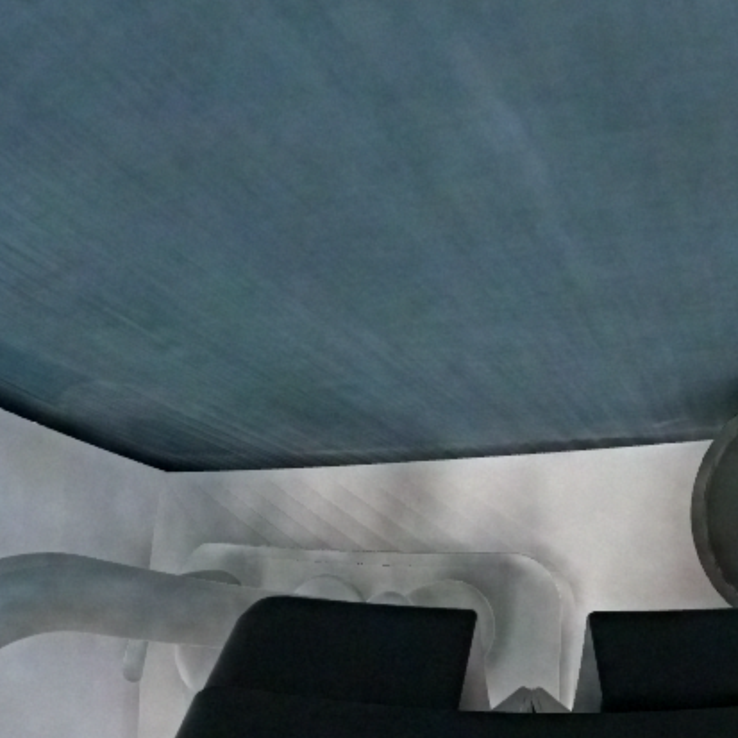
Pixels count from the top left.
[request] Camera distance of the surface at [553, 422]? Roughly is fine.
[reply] 20 cm
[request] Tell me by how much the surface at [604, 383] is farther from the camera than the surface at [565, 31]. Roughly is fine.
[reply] 9 cm
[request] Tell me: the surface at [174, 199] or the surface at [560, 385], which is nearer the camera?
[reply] The surface at [174, 199]
